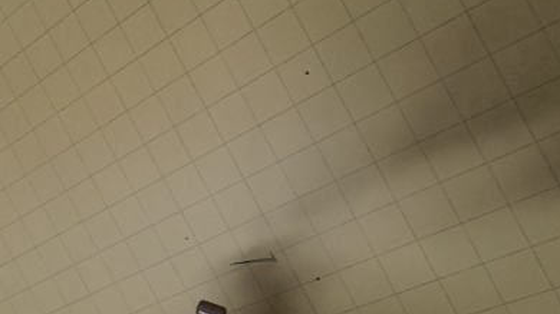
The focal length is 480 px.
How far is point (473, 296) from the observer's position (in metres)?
0.283

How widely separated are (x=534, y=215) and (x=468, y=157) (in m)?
0.045

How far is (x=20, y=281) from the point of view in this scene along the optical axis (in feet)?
1.171

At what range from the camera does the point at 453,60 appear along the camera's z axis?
0.862 ft

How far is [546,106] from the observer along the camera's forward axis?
258mm

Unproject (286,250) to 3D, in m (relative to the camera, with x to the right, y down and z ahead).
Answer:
(0.002, 0.059, 0.303)

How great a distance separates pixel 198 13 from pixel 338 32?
0.279 ft

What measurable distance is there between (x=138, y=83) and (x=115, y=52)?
2.6 centimetres

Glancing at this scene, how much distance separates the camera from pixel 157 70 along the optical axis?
0.300 m

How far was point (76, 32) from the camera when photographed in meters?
0.308

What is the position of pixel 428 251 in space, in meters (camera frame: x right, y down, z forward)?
(0.083, 0.054, 0.284)

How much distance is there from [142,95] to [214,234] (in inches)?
4.06

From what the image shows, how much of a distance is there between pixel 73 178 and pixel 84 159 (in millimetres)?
17

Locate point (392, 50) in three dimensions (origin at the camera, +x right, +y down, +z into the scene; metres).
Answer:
(0.060, -0.058, 0.268)

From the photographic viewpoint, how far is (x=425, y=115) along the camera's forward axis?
0.887 feet

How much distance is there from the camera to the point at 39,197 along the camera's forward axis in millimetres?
339

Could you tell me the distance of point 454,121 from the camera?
0.879ft
